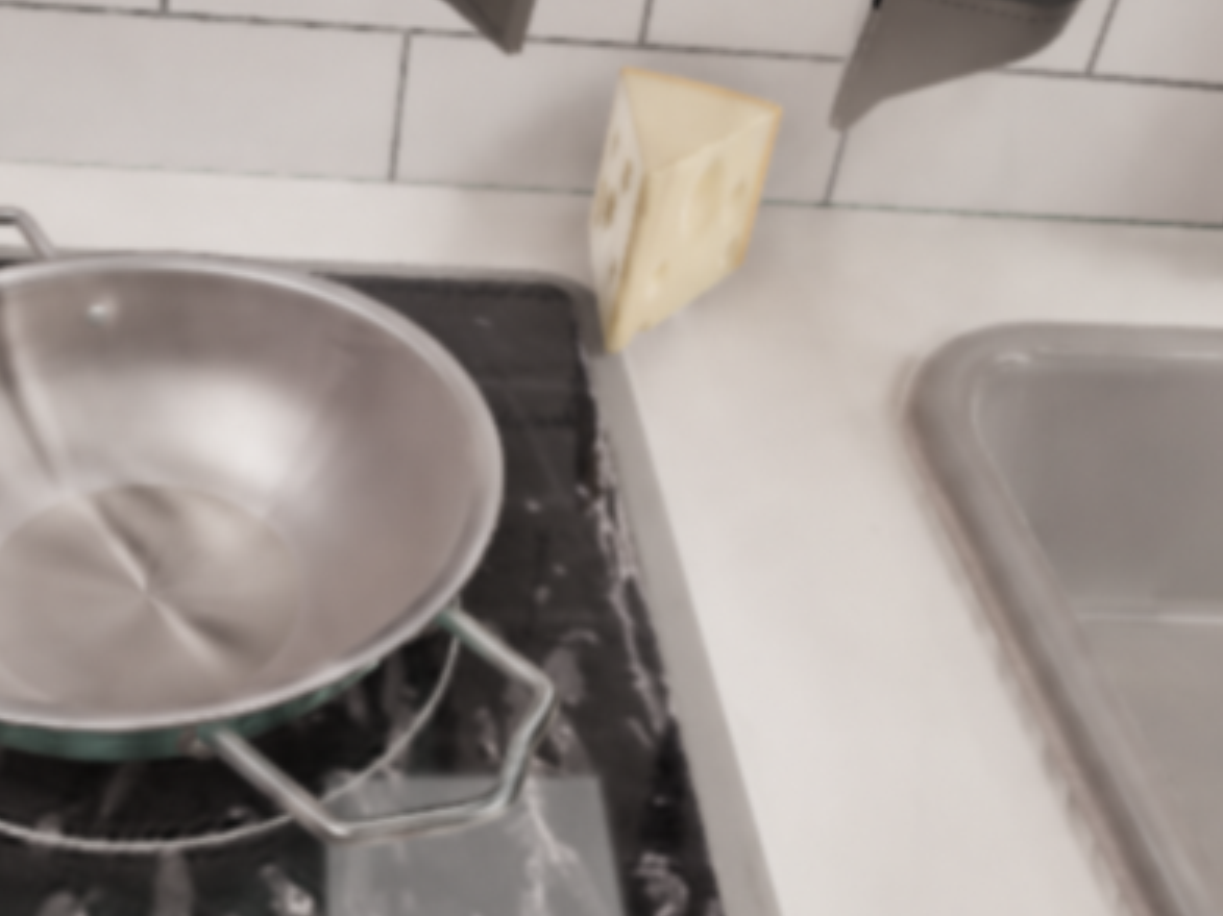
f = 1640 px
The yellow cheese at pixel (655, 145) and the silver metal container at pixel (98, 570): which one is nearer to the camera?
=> the silver metal container
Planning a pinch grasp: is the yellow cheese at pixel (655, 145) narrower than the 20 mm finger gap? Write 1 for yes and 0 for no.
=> 0
